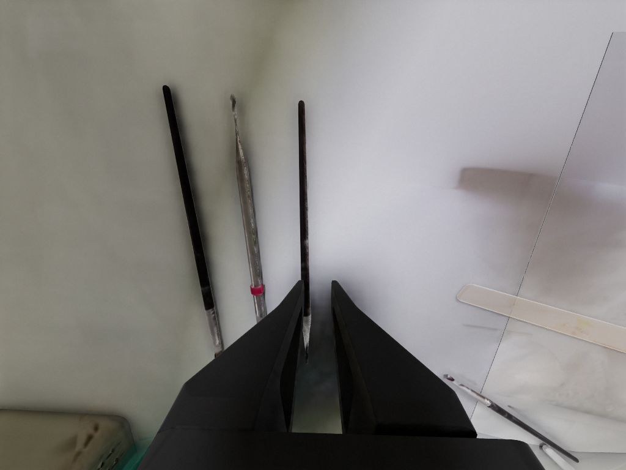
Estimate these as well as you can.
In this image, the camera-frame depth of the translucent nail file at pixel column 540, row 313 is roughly 0.127 m.
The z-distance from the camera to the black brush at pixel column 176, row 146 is 0.100 m.
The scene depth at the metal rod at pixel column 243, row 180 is 0.102 m.
